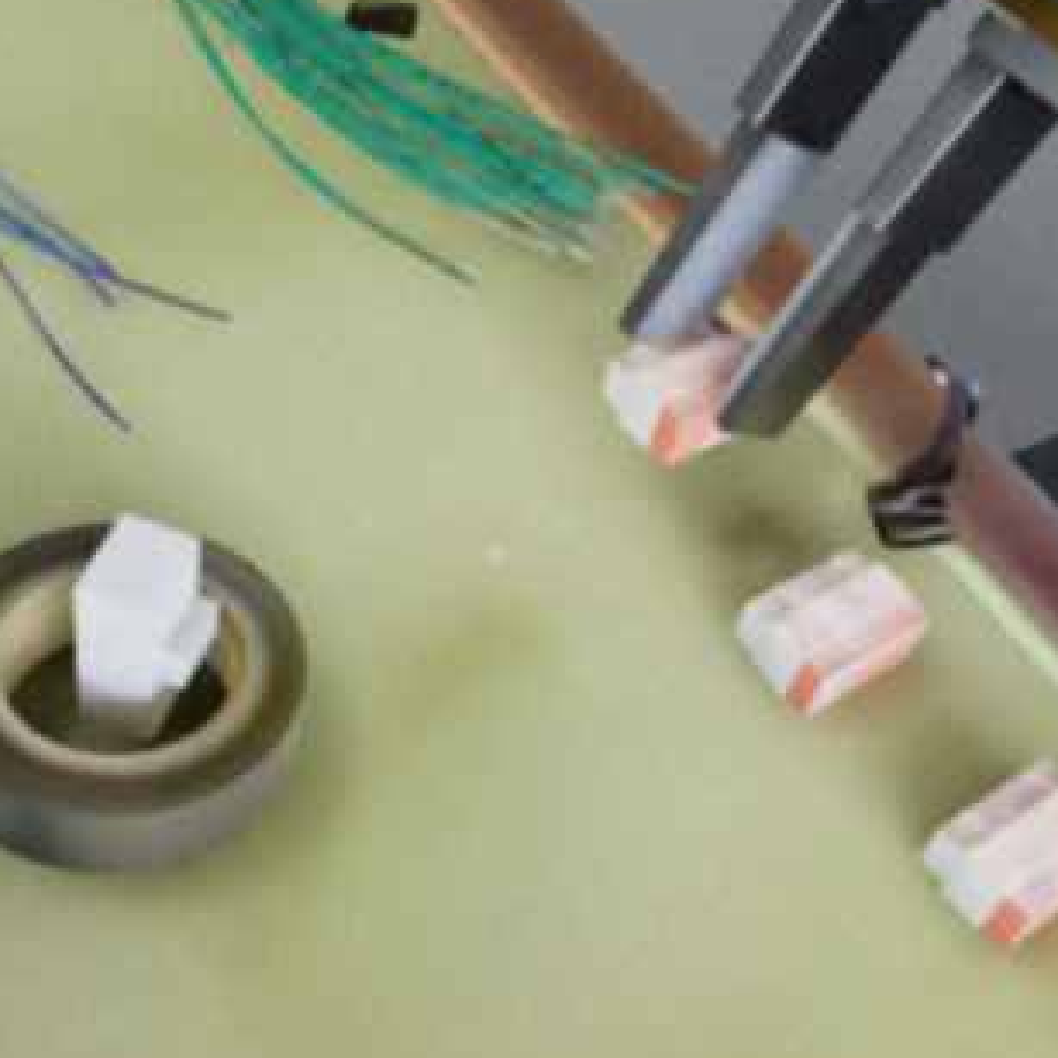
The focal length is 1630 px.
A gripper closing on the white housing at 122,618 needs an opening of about 2.2cm.
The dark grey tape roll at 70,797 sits 24.3cm from the camera.
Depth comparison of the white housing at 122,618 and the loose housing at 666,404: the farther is the loose housing.
